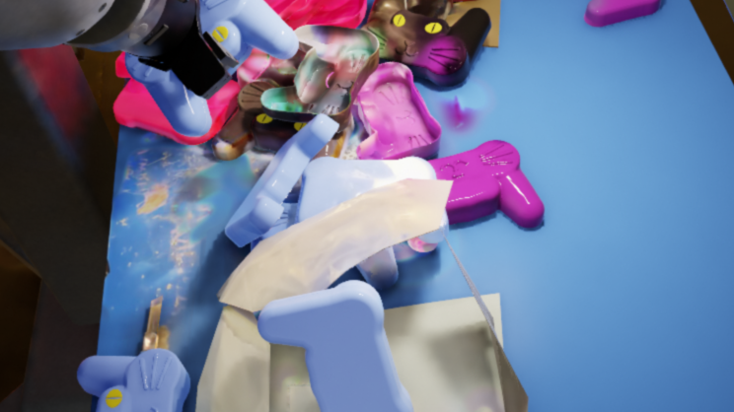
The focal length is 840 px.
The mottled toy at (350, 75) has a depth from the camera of 80.1 centimeters.
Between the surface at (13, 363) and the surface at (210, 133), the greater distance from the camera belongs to the surface at (13, 363).
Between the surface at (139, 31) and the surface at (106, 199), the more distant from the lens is the surface at (106, 199).
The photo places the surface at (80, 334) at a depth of 105.8 centimeters.
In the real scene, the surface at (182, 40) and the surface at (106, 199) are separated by 34.2 centimeters, point to point.
